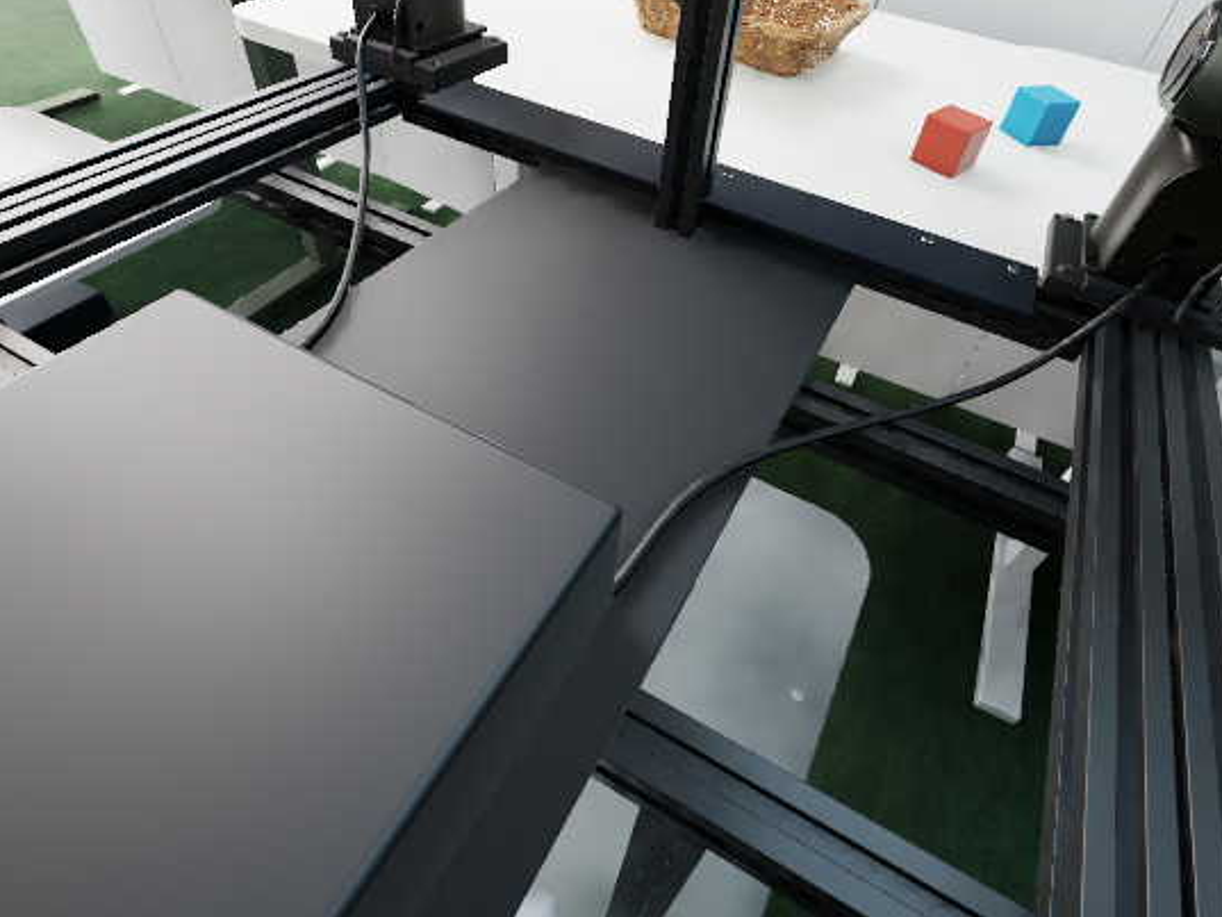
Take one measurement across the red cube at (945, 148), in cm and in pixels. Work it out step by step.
Physical size ≈ 6.8 cm
Edge pixels: (935, 172), (964, 109)
Size in the image = √((964 − 935)² + (172 − 109)²) = 69 px
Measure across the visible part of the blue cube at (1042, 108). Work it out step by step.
Physical size ≈ 7.3 cm
Edge pixels: (1024, 145), (1053, 86)
Size in the image = √((1053 − 1024)² + (145 − 86)²) = 66 px
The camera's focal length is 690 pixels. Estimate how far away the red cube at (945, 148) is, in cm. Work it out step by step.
Distance from the camera = focal length × physical size ÷ size in the image = 690 × 6.8 ÷ 69 = 68.0 cm
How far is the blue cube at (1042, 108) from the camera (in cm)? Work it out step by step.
Distance from the camera = focal length × physical size ÷ size in the image = 690 × 7.3 ÷ 66 = 76.3 cm
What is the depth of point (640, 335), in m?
0.43
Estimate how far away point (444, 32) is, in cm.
60.4
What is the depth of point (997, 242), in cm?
61.8
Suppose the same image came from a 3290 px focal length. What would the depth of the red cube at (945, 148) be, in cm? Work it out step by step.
Distance from the camera = focal length × physical size ÷ size in the image = 3290 × 6.8 ÷ 69 = 324.2 cm
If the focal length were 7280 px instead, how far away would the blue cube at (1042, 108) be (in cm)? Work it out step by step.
Distance from the camera = focal length × physical size ÷ size in the image = 7280 × 7.3 ÷ 66 = 805.2 cm
